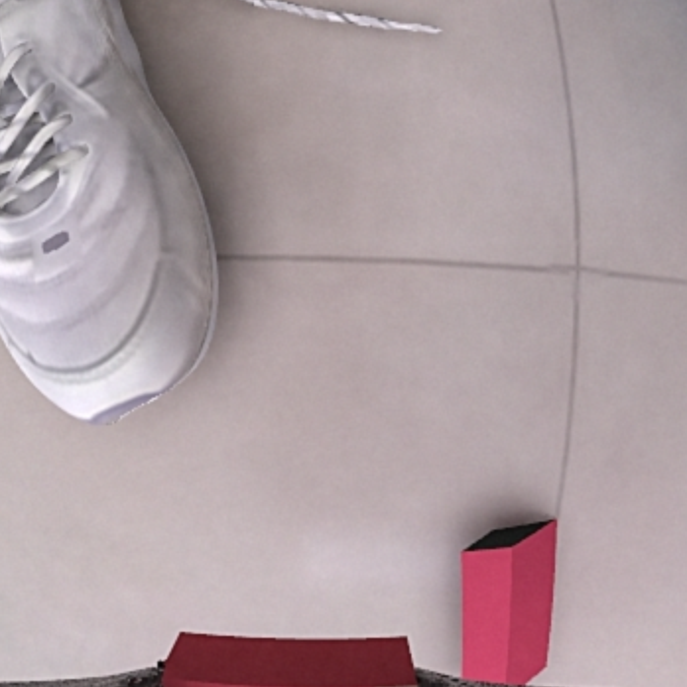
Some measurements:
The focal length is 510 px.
Length of the straight line joining pixel (x=546, y=542) and pixel (x=187, y=465) in cm? Answer: Estimated: 15.3 cm.
Is pixel (x=205, y=658) in front of pixel (x=546, y=542), as seen from the camera? Answer: yes
What distance separates pixel (x=187, y=465) from the camera in cm? Answer: About 19.4 cm.
What's the depth to pixel (x=182, y=4) in cm? Answer: Roughly 18.2 cm.
Estimate, in the real 3D scene, the distance from pixel (x=512, y=416) to pixel (x=182, y=4). Use cm. Answer: Roughly 22.5 cm.
Range to pixel (x=329, y=345) in cm? Answer: I'd estimate 19.2 cm.
